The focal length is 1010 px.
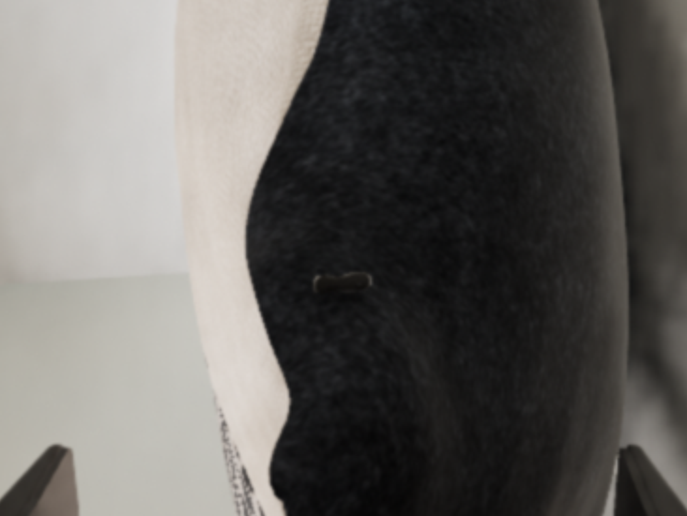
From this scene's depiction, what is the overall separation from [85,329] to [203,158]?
1.869ft

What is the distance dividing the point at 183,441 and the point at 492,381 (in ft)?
1.927

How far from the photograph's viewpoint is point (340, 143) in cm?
14.7

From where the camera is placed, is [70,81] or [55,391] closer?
[70,81]

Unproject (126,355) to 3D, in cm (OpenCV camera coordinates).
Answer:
(-16.0, 7.1, 75.9)

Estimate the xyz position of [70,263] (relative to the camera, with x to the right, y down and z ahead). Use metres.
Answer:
(-0.213, 0.004, 0.801)

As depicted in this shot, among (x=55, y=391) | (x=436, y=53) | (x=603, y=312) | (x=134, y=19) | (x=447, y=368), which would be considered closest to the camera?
(x=447, y=368)

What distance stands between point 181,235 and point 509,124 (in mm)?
653

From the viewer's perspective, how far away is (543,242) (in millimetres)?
161

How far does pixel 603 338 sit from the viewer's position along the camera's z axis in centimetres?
18.8

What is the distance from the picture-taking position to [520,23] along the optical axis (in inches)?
6.79

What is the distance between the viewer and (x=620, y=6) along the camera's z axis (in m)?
0.283

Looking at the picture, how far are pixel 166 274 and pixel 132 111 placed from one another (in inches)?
6.35

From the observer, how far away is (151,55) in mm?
677

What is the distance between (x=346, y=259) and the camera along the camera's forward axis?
0.431ft

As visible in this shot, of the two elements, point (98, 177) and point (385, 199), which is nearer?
point (385, 199)

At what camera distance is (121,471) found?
2.254ft

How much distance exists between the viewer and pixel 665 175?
10.27 inches

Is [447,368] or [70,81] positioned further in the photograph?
[70,81]

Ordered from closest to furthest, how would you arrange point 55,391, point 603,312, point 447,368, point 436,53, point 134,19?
point 447,368 < point 436,53 < point 603,312 < point 134,19 < point 55,391

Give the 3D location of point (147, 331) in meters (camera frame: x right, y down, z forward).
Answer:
(-0.148, 0.055, 0.776)

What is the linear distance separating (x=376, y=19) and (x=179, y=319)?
2.114 feet

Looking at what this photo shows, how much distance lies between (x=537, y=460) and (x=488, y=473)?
1.8 cm
